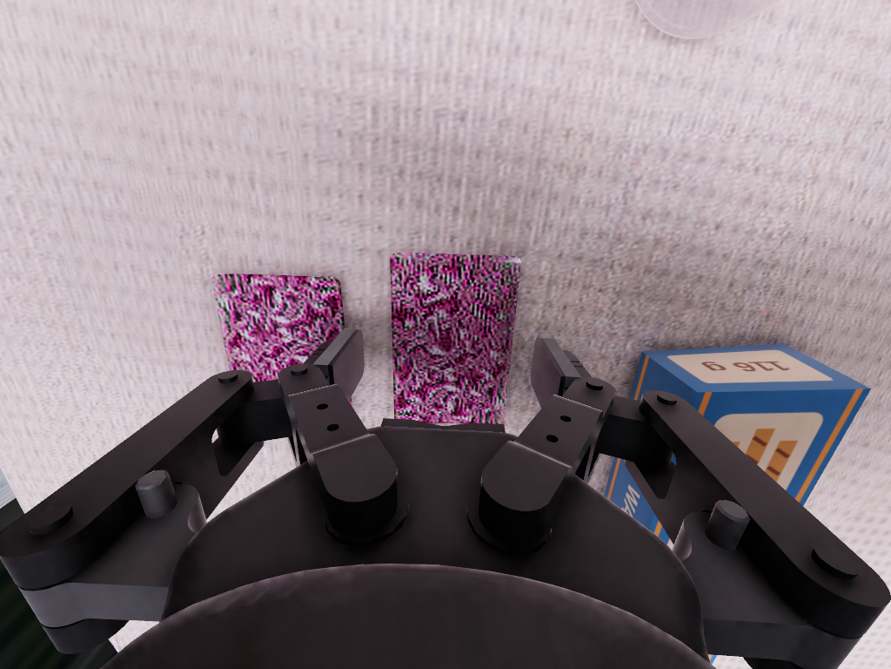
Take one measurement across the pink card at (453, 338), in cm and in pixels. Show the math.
True span ≈ 5.7 cm
Edges: (392, 336), (512, 340)
Span in the image = √((512 − 392)² + (340 − 336)²) = 120 px
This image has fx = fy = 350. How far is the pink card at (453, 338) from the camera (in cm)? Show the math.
Depth = focal length × true span ÷ span in the image = 350 × 5.7 ÷ 120 = 16.6 cm
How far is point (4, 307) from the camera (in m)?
0.165
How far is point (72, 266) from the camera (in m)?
0.157
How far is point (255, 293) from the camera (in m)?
0.157
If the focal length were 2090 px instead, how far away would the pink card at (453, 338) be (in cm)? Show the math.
Depth = focal length × true span ÷ span in the image = 2090 × 5.7 ÷ 120 = 99.3 cm
